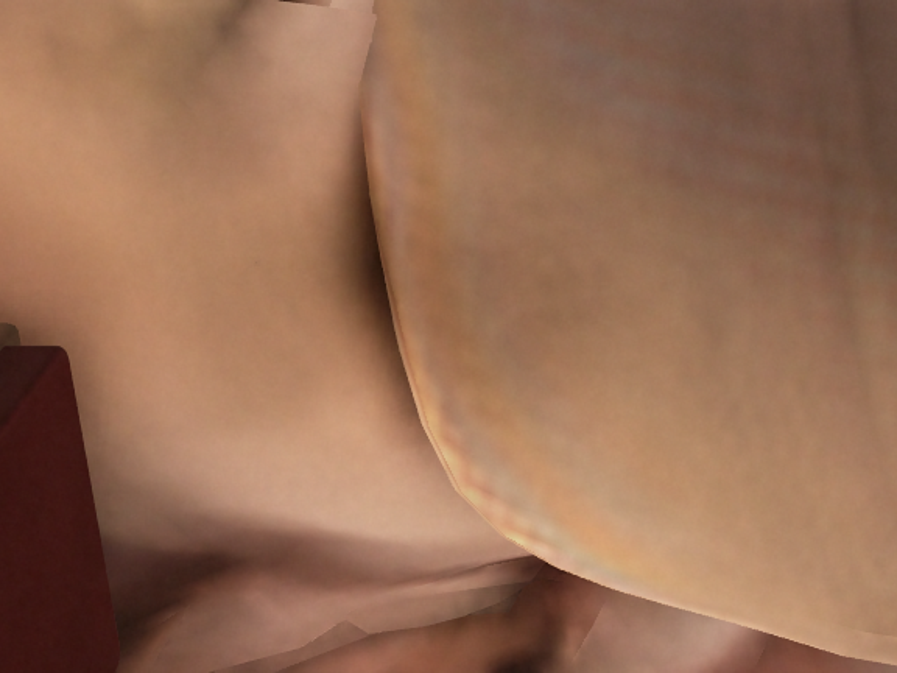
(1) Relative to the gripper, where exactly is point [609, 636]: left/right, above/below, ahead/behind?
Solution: 3 millimeters to the left / 46 millimeters down / 47 millimeters forward
